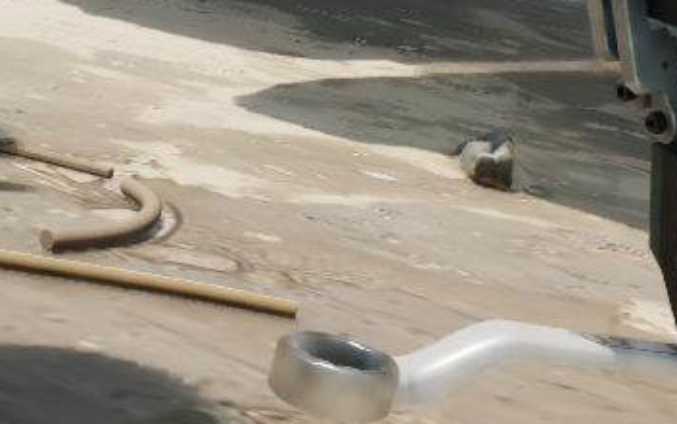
Q1. Work out how far the small shiny silver scrap at pixel x=493, y=146 is from the camera's viewpoint. Measure in cm.
A1. About 92.5 cm.

Q2. how far away is the silver ring wrench at pixel x=359, y=367 from the camera in this shot
Measure in cm.
A2. About 39.0 cm.

Q3. Find the distance between the curved brown rod at pixel x=106, y=171 and the camera. Measure in cm.
A3. About 75.4 cm.

Q4. Depth of the spot at x=79, y=233 from the viewer? Measure in cm.
A4. About 63.8 cm.

Q5. Which would the camera see as farther away: the spot at x=466, y=41 or the spot at x=73, y=411?
A5. The spot at x=466, y=41.

Q6. Which one is more in the foreground, the spot at x=626, y=37 or the spot at x=499, y=378?
A6. The spot at x=626, y=37.

Q7. Next: the spot at x=357, y=70 or the spot at x=587, y=325, which is closer to the camera?
A7. The spot at x=587, y=325.

Q8. What's the distance between the curved brown rod at pixel x=106, y=171 and the spot at x=357, y=70? Measure in cm.
A8. About 48.5 cm.

